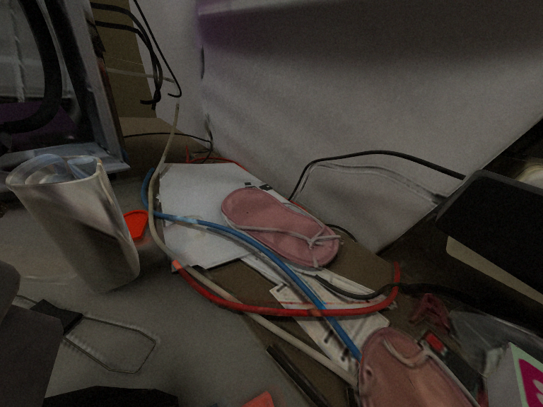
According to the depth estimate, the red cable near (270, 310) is 0.151 m from the camera.
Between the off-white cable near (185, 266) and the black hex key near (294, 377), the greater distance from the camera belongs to the off-white cable.
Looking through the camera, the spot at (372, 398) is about 0.120 m away.
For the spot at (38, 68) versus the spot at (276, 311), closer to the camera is the spot at (276, 311).
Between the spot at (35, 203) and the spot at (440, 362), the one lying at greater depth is the spot at (440, 362).
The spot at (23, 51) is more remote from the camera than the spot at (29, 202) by 0.083 m.
